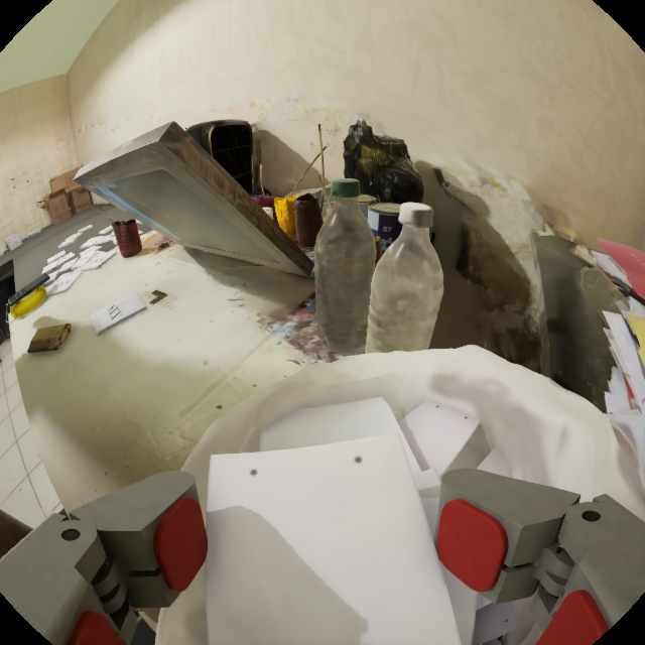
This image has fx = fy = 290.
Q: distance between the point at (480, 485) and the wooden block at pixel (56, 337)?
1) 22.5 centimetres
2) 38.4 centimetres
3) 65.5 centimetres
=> 3)
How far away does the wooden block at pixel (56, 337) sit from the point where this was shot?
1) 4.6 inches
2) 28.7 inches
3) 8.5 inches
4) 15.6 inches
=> 4)
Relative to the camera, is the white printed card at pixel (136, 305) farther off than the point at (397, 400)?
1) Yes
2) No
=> 1)
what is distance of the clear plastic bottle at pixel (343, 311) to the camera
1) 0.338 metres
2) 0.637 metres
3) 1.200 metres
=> 1)
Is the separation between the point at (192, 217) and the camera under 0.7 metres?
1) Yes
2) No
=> 1)
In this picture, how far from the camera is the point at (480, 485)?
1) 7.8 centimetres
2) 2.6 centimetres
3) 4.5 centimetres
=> 1)
